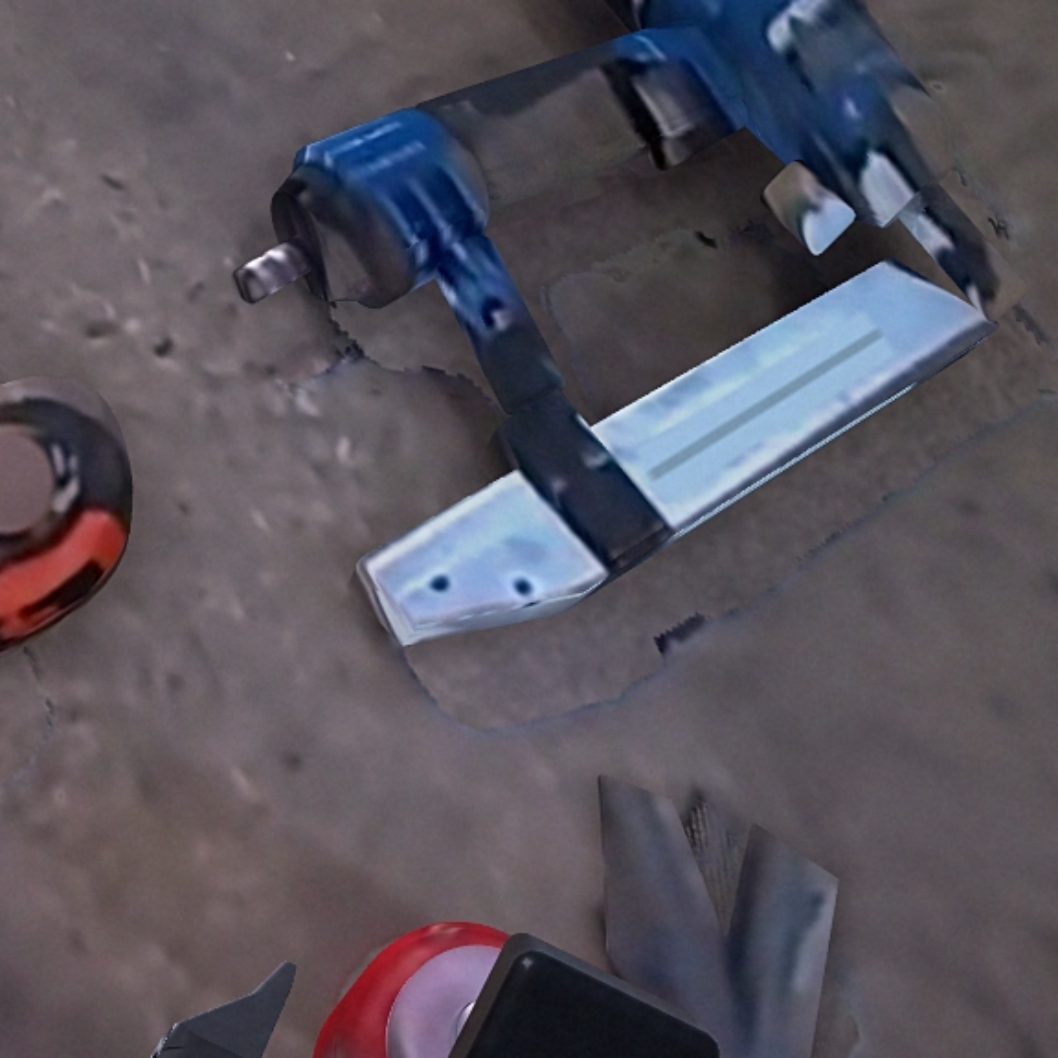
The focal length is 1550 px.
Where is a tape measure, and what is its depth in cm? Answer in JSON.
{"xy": [50, 460], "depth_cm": 52.1}
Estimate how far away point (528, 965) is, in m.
0.27
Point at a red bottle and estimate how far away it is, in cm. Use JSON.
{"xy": [388, 981], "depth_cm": 38.8}
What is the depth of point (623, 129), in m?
0.62
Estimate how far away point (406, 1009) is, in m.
0.37
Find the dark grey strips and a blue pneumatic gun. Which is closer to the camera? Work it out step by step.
Dark grey strips: at (741, 978), depth ≈ 56.5 cm
Blue pneumatic gun: at (645, 90), depth ≈ 62.2 cm
Comparison: 56.5 < 62.2
Answer: dark grey strips
